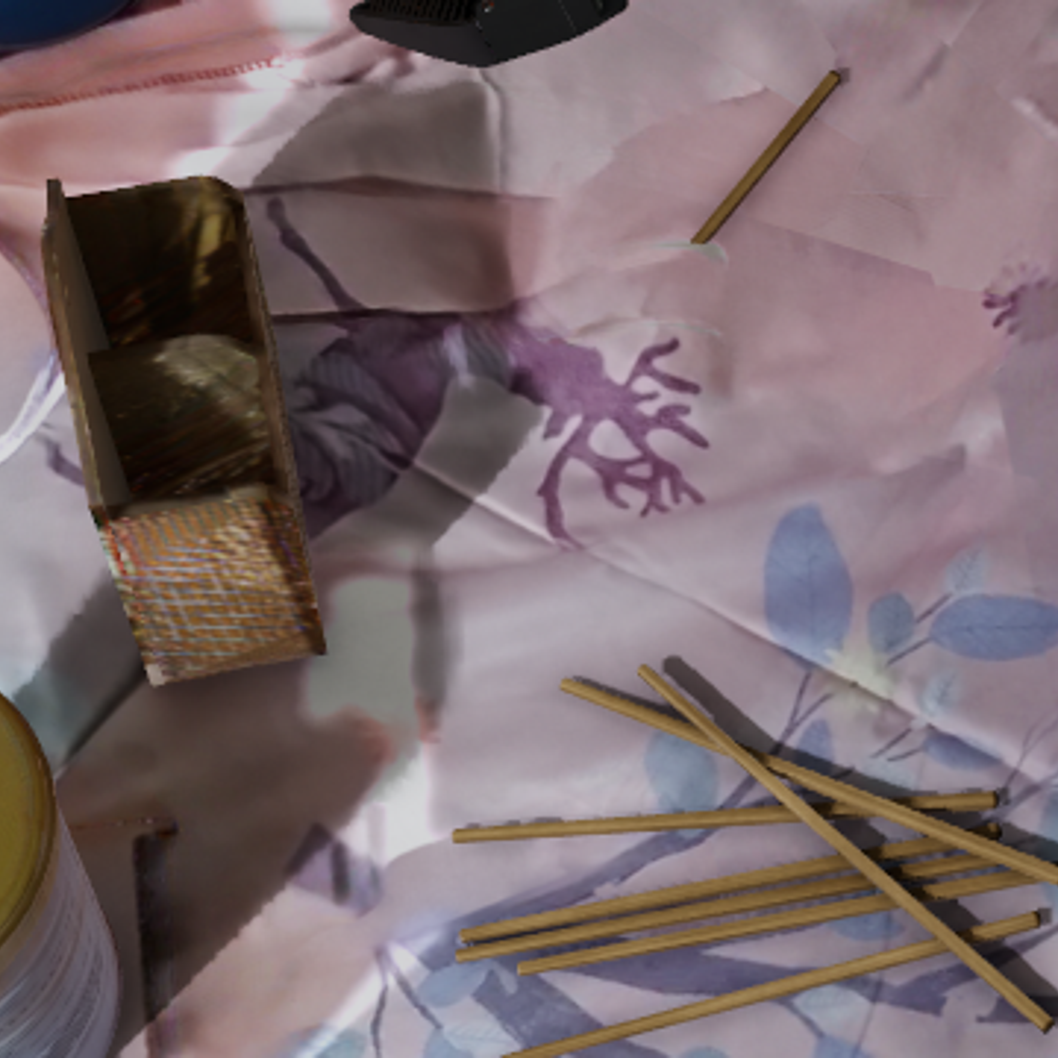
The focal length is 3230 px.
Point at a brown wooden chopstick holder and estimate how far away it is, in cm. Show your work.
Location: (139, 415)
Edge pixels: (136, 185), (226, 672)
Span in pixels = √((226 - 136)² + (672 - 185)²) = 495 px
Actual span ≈ 19.2 cm
Distance = focal length × actual span / span in pixels = 3230 × 19.2 / 495 = 125.3 cm
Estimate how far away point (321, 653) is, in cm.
126.5
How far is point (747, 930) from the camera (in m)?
1.206
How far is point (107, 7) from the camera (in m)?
1.391
